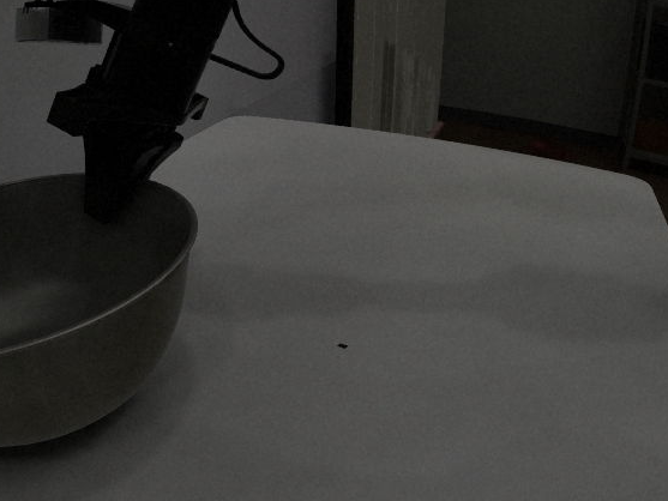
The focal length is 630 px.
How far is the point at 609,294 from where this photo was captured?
18.92 inches

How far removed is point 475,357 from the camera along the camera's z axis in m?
0.396

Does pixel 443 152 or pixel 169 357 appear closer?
pixel 169 357

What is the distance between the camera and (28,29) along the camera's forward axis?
333 mm

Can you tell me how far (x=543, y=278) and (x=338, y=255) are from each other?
0.171 m

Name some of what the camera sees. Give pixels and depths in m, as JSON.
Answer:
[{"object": "silver metal container", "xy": [79, 312], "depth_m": 0.401}]

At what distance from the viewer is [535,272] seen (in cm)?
50.6

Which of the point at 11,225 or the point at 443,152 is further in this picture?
the point at 443,152

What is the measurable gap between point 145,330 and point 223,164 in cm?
44.9

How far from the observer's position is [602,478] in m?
0.301

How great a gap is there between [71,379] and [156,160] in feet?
0.592

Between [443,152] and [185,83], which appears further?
[443,152]

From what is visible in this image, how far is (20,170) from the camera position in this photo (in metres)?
0.529

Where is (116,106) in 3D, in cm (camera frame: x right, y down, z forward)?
(-11.9, -8.3, 33.0)

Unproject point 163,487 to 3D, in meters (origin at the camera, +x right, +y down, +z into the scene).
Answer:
(-0.082, 0.116, 0.283)

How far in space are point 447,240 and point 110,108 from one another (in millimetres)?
327

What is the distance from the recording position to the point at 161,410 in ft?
1.095

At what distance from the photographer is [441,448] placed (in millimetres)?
320
